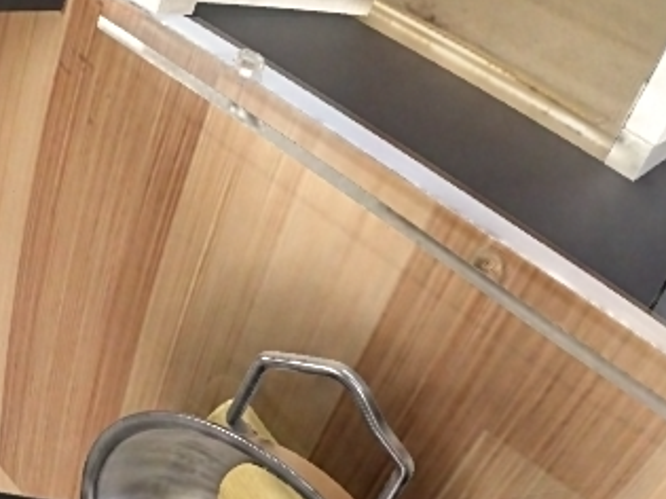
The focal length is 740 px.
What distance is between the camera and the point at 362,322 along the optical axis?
157 mm

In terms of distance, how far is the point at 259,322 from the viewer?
0.174 metres

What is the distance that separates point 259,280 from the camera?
0.560 feet

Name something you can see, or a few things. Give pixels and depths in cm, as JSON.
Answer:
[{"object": "silver metal pan", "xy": [180, 451], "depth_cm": 17.2}]

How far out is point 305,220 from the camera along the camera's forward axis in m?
0.159

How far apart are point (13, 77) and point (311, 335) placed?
0.129 metres

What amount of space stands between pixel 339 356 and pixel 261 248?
3.0 cm

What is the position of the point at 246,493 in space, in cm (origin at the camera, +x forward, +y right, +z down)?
(17.3, -2.2, 6.0)

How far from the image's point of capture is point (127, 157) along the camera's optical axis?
18.8cm

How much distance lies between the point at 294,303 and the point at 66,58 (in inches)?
3.88

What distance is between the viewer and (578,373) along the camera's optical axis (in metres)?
0.131

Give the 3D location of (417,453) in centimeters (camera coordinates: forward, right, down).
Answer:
(15.6, 1.8, 4.5)

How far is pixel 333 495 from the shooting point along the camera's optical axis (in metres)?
0.137

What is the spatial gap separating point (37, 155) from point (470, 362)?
0.146 meters

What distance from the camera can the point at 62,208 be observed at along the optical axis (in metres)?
0.210
